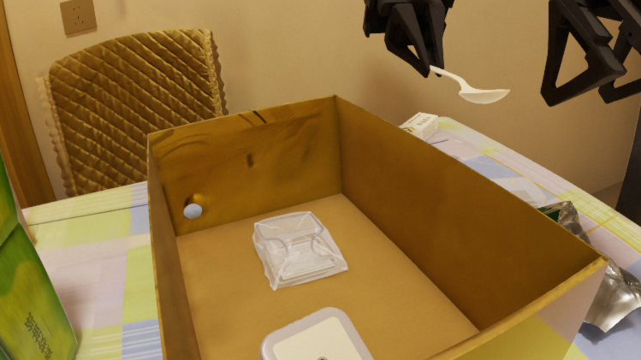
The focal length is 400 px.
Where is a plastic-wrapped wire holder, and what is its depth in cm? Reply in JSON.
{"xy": [314, 250], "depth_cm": 35.8}
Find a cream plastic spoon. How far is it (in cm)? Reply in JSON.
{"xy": [483, 94], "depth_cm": 26.0}
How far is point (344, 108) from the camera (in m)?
0.415
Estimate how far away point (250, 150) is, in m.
0.427
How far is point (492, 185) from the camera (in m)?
0.228
